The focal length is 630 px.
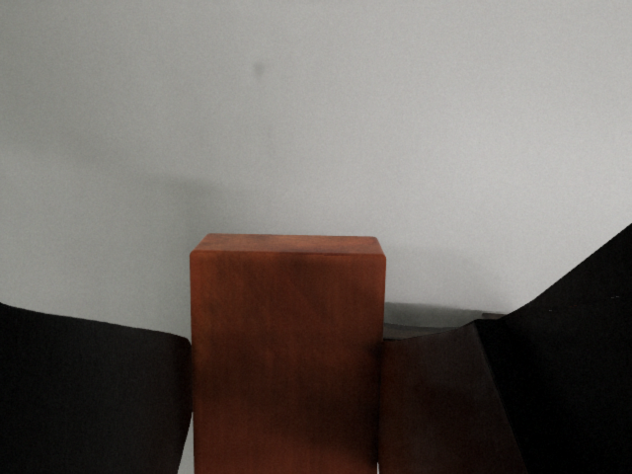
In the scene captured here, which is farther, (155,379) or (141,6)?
(141,6)

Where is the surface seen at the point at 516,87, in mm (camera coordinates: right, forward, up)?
(50, 156, 37)

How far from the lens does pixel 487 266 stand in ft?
0.537

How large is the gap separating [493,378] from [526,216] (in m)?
0.129

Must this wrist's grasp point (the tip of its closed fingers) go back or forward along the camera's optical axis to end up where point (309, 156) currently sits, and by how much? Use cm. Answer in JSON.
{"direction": "forward", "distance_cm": 5.8}

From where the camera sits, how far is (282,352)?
94mm

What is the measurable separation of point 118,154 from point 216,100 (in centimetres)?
2.9

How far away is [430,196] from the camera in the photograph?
0.529 feet

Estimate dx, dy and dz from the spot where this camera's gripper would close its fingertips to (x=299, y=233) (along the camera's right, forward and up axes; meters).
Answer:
(0.000, 0.062, 0.015)

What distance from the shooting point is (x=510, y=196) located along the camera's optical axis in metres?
0.161

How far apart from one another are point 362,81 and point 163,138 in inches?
2.08

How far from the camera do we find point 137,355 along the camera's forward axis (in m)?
0.075

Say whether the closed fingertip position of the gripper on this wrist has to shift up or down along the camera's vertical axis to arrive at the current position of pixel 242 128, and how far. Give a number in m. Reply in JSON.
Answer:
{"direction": "up", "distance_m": 0.042}

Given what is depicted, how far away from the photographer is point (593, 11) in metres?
0.153

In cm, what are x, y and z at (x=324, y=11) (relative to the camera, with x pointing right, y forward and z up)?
(0.2, 15.5, 5.6)

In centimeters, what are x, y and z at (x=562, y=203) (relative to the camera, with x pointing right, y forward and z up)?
(6.3, 16.0, 0.8)

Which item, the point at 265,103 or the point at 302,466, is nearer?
the point at 302,466

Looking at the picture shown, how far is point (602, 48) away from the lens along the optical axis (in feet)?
0.506

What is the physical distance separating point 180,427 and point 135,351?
0.092ft

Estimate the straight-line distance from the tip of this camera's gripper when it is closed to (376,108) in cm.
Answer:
7.6

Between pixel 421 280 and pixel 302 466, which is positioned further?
pixel 421 280

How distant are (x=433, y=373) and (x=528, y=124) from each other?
0.116 meters

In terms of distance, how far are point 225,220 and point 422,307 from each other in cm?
5.7

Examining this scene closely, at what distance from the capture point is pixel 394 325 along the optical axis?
0.483 feet

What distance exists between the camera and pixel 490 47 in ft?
0.508
